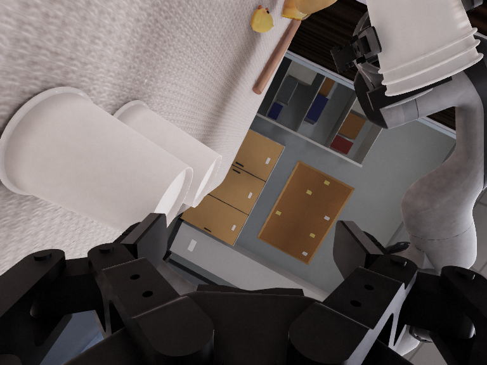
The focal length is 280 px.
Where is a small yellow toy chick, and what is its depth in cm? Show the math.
Pixel: (260, 25)
Opposite edges: (252, 15), (273, 24)
Size in the image = sqrt((273 - 252)^2 + (24 - 15)^2) = 23 px
Actual size: about 3.4 cm
Distance from the camera = focal length * actual size / size in the image = 280 * 3.4 / 23 = 41.4 cm
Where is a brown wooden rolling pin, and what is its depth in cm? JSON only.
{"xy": [258, 89], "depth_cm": 69.2}
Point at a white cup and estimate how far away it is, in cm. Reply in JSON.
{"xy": [433, 78], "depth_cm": 22.4}
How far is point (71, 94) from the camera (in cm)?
16.8
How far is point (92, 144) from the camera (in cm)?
15.1
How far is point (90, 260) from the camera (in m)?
0.093
